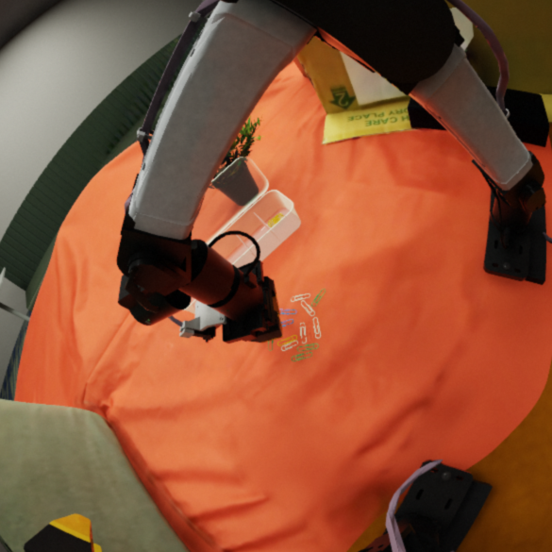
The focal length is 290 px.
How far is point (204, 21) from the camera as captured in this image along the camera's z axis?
11.6 centimetres

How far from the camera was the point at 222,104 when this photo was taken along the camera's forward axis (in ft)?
0.48

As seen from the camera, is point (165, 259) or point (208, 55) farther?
point (165, 259)

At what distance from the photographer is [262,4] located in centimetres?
9.6

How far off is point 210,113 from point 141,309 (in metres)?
0.23

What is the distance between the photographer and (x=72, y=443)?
373 mm

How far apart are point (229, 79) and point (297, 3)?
5.9 centimetres

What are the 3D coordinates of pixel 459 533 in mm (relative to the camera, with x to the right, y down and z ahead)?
(214, 311, 195)

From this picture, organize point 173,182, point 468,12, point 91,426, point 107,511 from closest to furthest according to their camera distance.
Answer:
point 468,12 < point 173,182 < point 107,511 < point 91,426

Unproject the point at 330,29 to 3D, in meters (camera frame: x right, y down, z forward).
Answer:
(0.025, -0.118, 0.101)

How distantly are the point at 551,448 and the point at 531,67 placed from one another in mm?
750

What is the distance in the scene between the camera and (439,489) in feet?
0.77

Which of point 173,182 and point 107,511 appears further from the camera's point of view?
point 107,511

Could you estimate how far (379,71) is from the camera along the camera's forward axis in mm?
121

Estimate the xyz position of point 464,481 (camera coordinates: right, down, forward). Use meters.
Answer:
(0.215, 0.241, 0.223)

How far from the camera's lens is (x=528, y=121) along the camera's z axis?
33.0 cm

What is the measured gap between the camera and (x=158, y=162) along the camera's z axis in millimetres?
170

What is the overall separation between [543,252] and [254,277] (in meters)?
0.42

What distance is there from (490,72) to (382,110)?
11.70 inches

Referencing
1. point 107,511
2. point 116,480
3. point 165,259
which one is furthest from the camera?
point 116,480

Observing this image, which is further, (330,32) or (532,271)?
(532,271)

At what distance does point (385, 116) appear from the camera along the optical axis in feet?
1.89

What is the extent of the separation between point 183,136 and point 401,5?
0.15 metres
